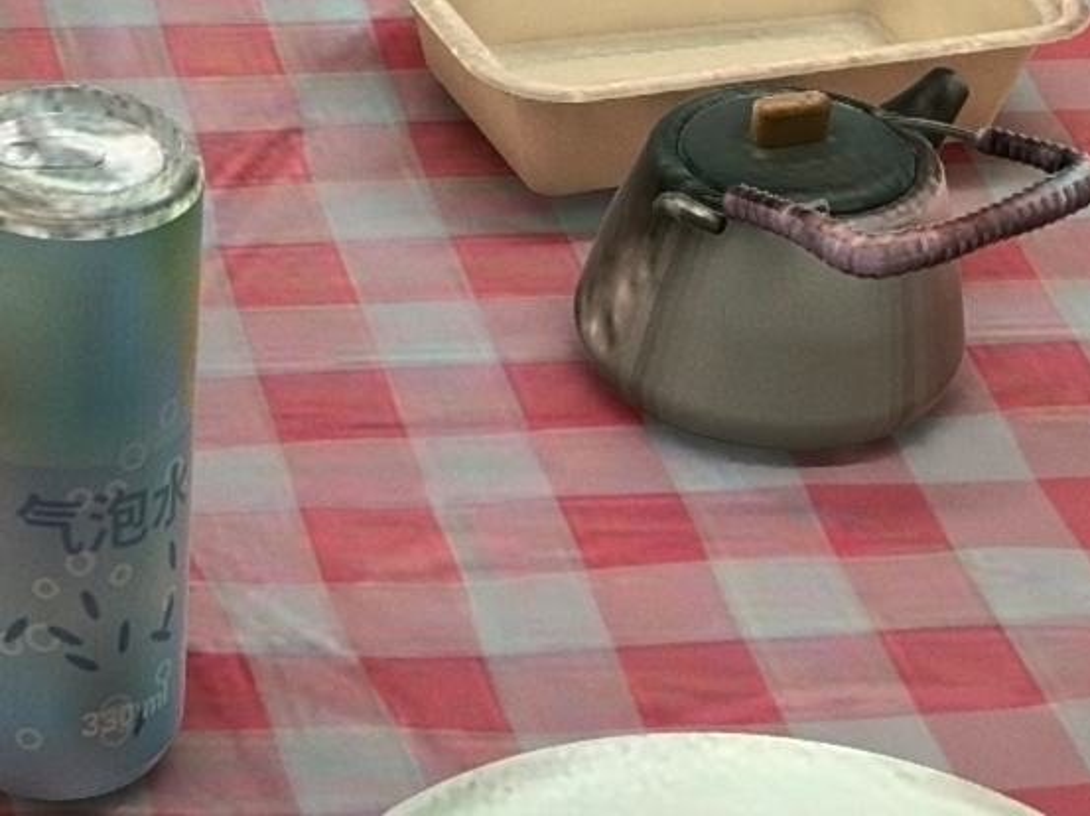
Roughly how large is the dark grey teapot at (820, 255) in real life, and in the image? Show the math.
True size ≈ 9.6 cm
Edges: (644, 144), (963, 345)
Size in pixels = √((963 - 644)² + (345 - 144)²) = 377 px
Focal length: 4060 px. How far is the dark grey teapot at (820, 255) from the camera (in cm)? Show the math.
Depth = focal length × true size / size in pixels = 4060 × 9.6 / 377 = 103.4 cm
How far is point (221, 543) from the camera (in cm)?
95.6
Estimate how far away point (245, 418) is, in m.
1.002
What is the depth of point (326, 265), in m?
1.069
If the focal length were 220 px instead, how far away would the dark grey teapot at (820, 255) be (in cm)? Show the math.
Depth = focal length × true size / size in pixels = 220 × 9.6 / 377 = 5.6 cm
